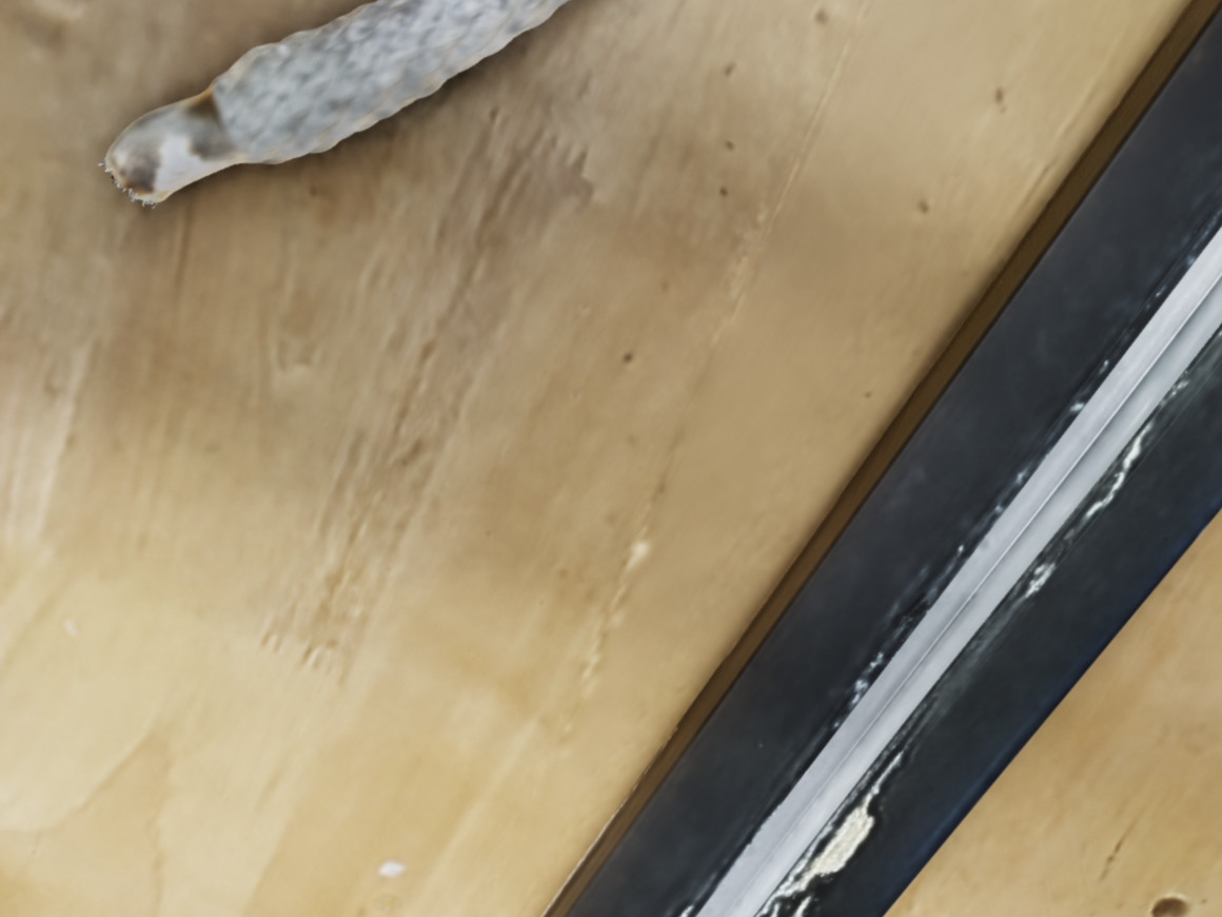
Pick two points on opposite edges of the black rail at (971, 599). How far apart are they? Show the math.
True span: about 7.0 cm
Edge pixels: (834, 502), (1081, 677)
Span in the image = sqrt((1081 - 834)^2 + (677 - 502)^2) = 303 px
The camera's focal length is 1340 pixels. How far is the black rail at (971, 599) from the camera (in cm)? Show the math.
Distance from the camera = focal length * true span / span in the image = 1340 * 7.0 / 303 = 31.0 cm
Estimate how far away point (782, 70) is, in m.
0.265
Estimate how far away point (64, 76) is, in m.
0.257
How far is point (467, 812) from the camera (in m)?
0.334
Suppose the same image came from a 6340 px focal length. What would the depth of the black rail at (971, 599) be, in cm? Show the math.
Distance from the camera = focal length * true span / span in the image = 6340 * 7.0 / 303 = 146.5 cm
